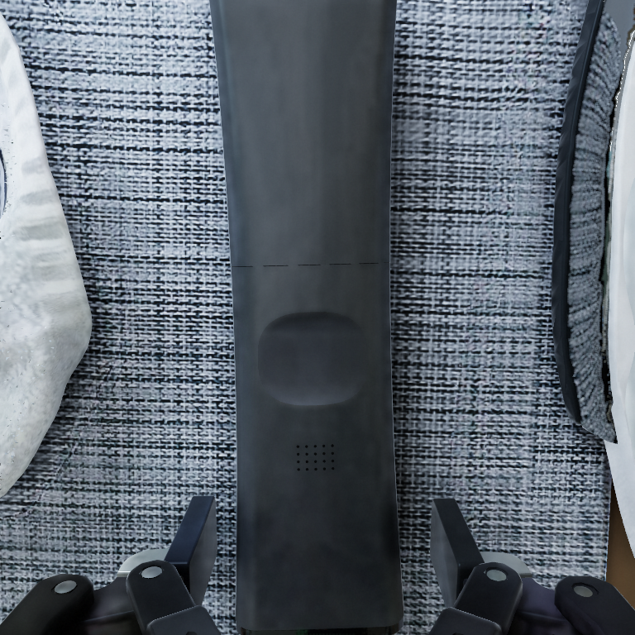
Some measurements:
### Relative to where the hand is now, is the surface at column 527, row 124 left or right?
Right

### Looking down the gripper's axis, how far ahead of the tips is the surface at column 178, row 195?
1.1 centimetres

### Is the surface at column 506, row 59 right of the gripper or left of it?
Right

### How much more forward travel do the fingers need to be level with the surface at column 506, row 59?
1.5 centimetres

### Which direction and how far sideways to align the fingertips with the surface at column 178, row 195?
Left 4.6 centimetres

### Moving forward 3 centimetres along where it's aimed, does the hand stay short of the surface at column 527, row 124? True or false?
False

